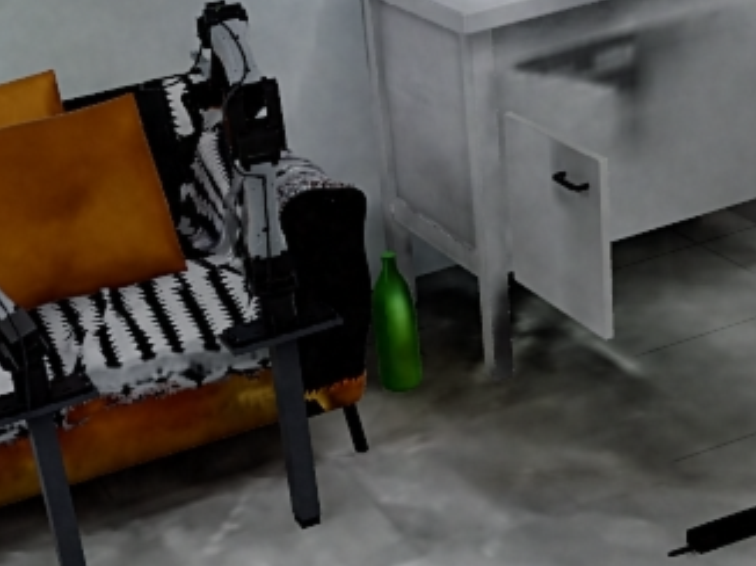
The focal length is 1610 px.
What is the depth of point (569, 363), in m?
3.48
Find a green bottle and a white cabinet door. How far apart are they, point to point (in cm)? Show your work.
Green bottle: at (390, 344), depth ≈ 342.3 cm
White cabinet door: at (557, 214), depth ≈ 309.5 cm
Offset in the image plane ≈ 36.8 cm
Depth offset = 342.3 - 309.5 = 32.8 cm
Distance = √(offset in the image plane² + depth offset²) = √(36.8² + 32.8²) = 49.3 cm
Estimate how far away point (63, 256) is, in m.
3.10
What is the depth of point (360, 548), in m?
2.98
